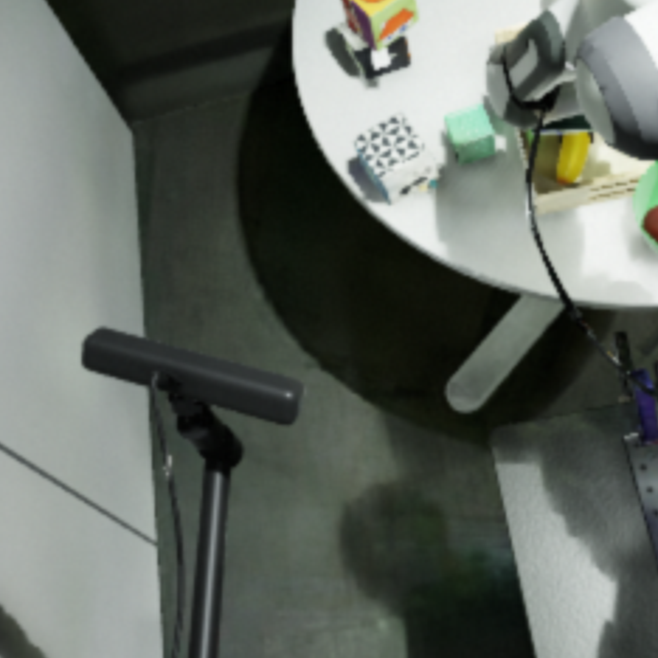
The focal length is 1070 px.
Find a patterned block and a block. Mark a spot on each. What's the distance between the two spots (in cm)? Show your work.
Patterned block: pixel (400, 172), depth ≈ 143.8 cm
Block: pixel (392, 12), depth ≈ 147.8 cm
Gap in the image plane ≈ 22.3 cm
Depth gap = 147.8 - 143.8 = 4.0 cm
Total distance = √(gap in the image plane² + depth gap²) = √(22.3² + 4.0²) = 22.7 cm
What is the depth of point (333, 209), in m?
2.377
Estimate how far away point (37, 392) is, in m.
1.701
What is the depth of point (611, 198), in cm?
141.4
